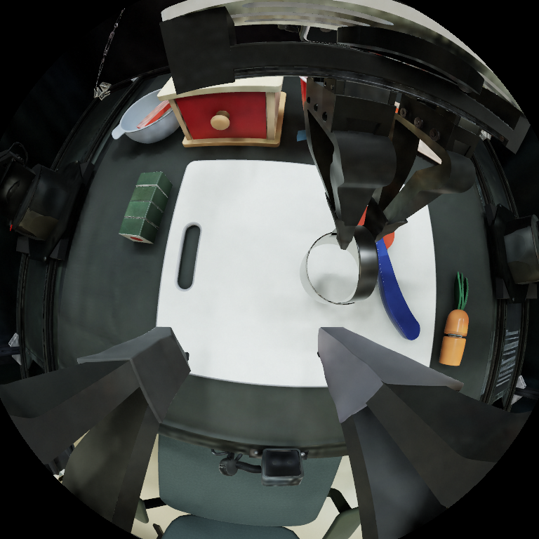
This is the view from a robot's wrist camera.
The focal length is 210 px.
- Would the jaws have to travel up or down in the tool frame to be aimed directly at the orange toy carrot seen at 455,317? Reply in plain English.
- In the tool frame, the vertical direction toward the orange toy carrot seen at 455,317 is down.
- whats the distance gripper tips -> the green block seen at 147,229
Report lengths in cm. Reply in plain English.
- The distance separating the green block seen at 147,229 from the fingertips is 21.6 cm.
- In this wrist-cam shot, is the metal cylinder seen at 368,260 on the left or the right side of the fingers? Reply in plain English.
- To bring the tool in line with the metal cylinder seen at 368,260, nudge it right.
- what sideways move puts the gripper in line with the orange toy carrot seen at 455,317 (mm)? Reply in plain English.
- The lateral offset of the orange toy carrot seen at 455,317 from the gripper fingertips is 259 mm right.
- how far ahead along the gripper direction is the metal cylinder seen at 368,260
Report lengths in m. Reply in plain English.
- Along the tool axis, the metal cylinder seen at 368,260 sits beyond the tool tip by 0.039 m.
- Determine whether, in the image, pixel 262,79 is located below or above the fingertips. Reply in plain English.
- Pixel 262,79 appears above the fingertips in the image.
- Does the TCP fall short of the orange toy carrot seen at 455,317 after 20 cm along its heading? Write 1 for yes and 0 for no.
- 0
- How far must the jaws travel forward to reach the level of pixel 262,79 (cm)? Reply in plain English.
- Along the tool axis, pixel 262,79 sits beyond the tool tip by 13.3 cm.
